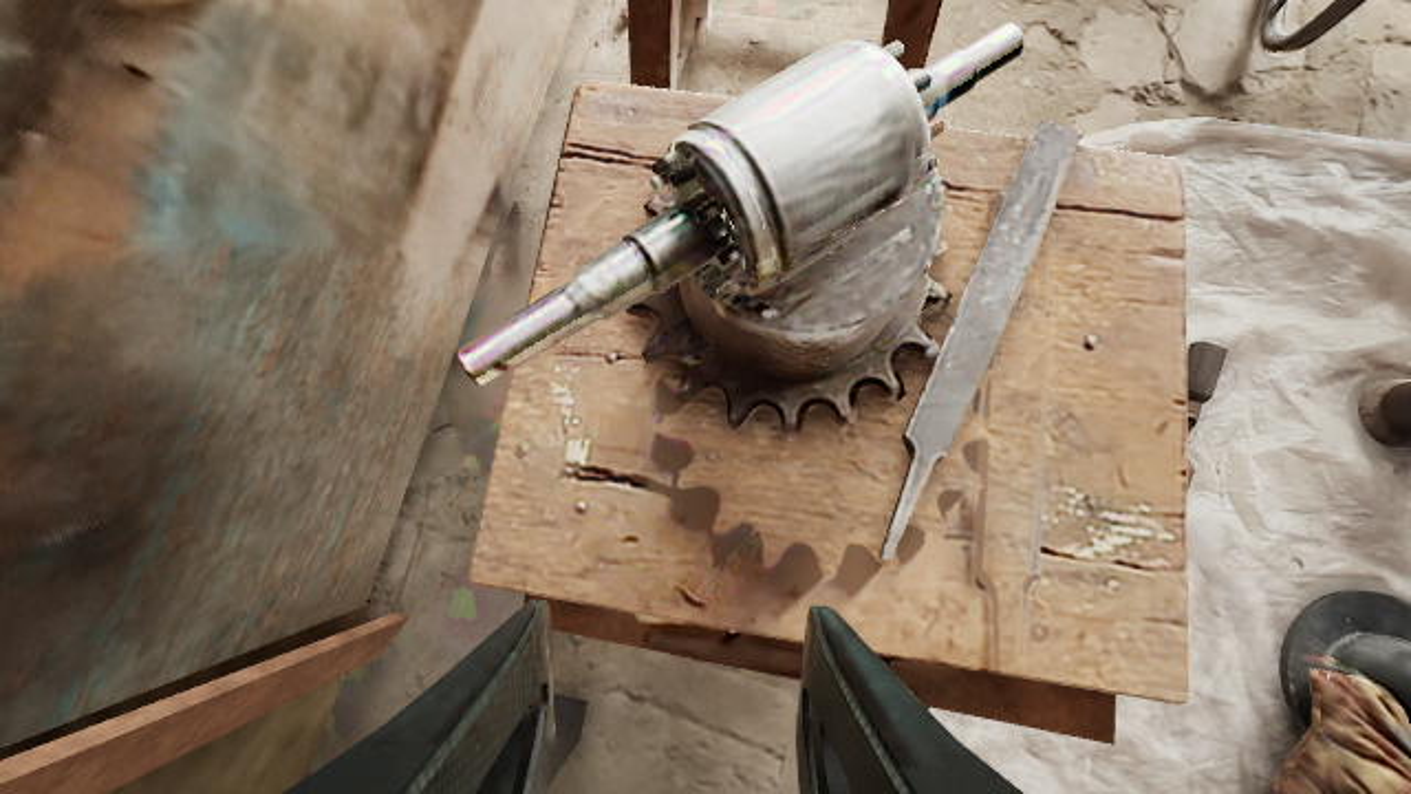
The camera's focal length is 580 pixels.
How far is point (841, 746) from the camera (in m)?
0.069
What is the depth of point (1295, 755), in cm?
57.1
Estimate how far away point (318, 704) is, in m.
0.645
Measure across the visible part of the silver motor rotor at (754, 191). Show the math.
Actual size ~ 20.1 cm
Edge pixels: (463, 367), (1022, 31)
Size in pixels = sqrt((1022 - 463)**2 + (367 - 31)**2) = 652 px
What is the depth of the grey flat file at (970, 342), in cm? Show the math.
Actual size ~ 22.4 cm
Edge pixels: (879, 550), (1064, 128)
Size in pixels = sqrt((1064 - 879)**2 + (550 - 128)**2) = 461 px
Depth = focal length * actual size / size in pixels = 580 * 22.4 / 461 = 28.2 cm
